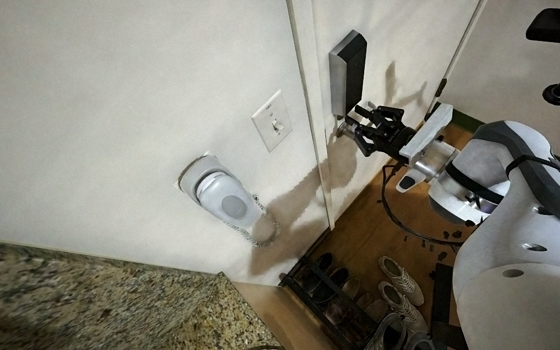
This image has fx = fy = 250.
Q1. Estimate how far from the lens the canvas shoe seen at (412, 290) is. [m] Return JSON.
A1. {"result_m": 1.250}

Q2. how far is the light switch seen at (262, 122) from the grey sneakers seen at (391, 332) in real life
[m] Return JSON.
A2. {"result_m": 0.972}

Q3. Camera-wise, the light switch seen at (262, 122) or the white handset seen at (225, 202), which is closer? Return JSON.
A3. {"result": "white handset"}

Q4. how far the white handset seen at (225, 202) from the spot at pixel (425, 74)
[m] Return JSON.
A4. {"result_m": 1.073}

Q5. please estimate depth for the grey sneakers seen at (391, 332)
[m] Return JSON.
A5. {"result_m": 0.952}

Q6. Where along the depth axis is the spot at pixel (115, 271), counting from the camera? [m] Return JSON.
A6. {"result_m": 0.359}

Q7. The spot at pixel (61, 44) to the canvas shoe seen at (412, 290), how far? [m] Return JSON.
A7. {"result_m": 1.500}

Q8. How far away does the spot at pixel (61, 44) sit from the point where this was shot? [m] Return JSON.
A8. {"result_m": 0.197}

